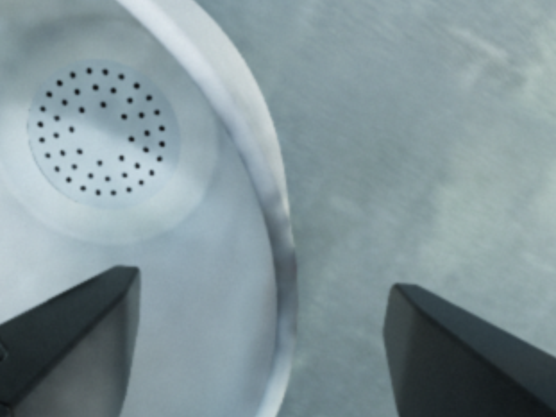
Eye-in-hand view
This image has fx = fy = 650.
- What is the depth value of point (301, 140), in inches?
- Roughly 8.0 inches.
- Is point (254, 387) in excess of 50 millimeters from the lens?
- Yep.
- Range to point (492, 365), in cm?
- Roughly 7.6 centimeters.
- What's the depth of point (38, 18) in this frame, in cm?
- Roughly 18.5 centimeters.
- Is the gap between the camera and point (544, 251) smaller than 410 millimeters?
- Yep.
